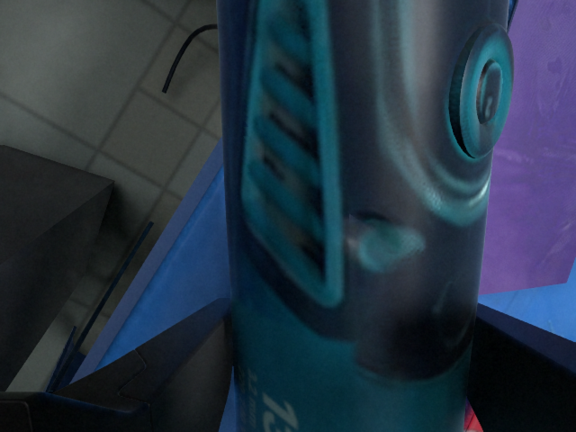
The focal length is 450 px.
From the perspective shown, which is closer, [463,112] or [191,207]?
[463,112]

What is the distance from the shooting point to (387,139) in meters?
0.063

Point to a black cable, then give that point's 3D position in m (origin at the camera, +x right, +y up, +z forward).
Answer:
(192, 35), at (-0.117, 0.221, 0.549)

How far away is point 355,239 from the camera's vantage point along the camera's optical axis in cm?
6.9

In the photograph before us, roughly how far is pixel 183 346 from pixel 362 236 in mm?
36

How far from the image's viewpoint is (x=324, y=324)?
7.3cm

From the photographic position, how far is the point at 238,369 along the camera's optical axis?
9.4cm

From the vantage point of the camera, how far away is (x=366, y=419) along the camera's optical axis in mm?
76

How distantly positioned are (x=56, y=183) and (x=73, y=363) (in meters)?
0.282

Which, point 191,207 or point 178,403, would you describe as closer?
point 178,403

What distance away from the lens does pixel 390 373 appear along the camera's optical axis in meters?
0.074

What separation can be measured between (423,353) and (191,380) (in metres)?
0.039

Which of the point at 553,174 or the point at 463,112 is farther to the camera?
the point at 553,174

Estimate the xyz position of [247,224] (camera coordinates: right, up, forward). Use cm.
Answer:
(-0.7, -0.2, 8.0)

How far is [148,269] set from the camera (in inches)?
7.77

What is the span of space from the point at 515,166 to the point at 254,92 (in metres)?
0.159

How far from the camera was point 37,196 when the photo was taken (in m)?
0.382

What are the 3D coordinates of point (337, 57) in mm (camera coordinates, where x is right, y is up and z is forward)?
(7, 22, 61)
